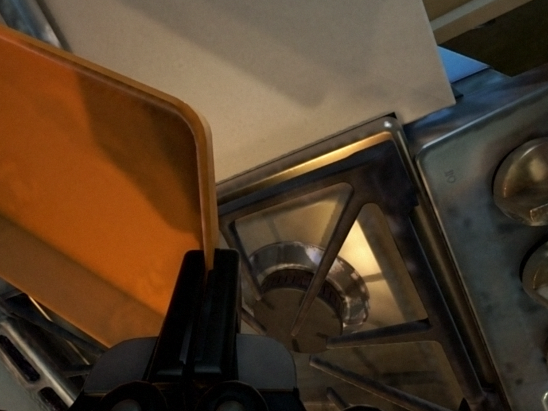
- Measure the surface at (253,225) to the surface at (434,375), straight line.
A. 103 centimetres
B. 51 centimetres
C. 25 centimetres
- C
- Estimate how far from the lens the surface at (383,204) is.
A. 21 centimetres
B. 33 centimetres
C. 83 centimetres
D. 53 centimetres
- A
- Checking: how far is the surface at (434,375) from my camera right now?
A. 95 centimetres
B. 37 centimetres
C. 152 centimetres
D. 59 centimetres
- B
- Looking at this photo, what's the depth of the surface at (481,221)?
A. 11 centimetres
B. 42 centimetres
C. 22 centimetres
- C
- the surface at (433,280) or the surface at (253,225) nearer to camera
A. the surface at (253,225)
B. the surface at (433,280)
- B
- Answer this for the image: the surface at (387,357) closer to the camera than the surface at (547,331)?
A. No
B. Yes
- A
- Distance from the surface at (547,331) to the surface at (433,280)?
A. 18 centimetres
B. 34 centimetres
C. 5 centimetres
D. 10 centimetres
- D
